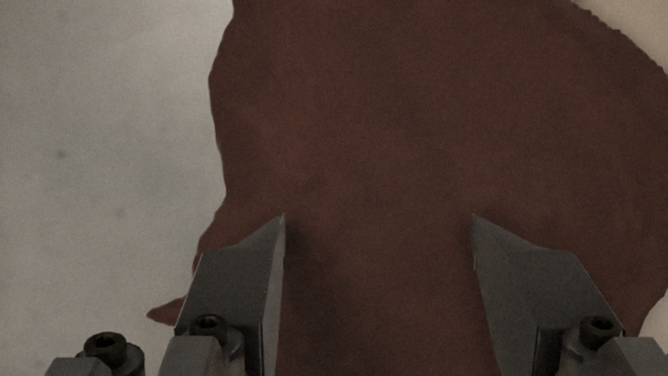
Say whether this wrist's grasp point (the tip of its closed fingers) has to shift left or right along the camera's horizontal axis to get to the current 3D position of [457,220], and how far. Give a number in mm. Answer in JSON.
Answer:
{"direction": "right", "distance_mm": 19}

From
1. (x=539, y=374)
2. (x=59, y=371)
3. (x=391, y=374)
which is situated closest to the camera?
(x=59, y=371)

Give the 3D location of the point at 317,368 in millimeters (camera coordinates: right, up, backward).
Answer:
(-4, -40, -167)

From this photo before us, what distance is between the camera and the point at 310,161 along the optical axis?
17.0 cm

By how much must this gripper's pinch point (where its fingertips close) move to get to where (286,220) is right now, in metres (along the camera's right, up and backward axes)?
(-0.020, 0.000, -0.004)

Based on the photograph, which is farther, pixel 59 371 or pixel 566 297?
pixel 566 297

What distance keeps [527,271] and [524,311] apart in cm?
1.1

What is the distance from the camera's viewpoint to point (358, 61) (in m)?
0.170

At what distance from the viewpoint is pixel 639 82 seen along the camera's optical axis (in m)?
0.173

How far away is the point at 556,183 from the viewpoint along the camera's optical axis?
0.170 metres

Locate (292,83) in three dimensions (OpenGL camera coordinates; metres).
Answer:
(-0.010, 0.024, -0.171)

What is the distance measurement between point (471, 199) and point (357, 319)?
1.48 inches

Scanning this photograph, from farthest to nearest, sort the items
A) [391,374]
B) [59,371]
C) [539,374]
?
[391,374], [539,374], [59,371]

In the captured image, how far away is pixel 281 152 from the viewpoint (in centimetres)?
17.1

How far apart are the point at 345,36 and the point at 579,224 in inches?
2.69

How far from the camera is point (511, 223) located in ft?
0.553

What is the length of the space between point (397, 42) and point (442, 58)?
1.1 cm

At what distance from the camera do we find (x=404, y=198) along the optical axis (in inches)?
6.67

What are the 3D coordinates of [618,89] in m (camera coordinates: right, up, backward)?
(0.065, 0.023, -0.171)

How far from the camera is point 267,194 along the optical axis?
0.563 feet

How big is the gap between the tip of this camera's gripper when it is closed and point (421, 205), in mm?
12

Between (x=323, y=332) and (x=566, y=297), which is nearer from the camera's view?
(x=566, y=297)

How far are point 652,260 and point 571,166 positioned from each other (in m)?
0.029

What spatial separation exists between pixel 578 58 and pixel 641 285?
0.177 ft

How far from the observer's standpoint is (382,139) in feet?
0.558

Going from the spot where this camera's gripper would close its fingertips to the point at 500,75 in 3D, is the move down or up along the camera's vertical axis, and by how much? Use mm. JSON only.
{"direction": "up", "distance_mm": 33}

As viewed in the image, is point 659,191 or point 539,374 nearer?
point 539,374
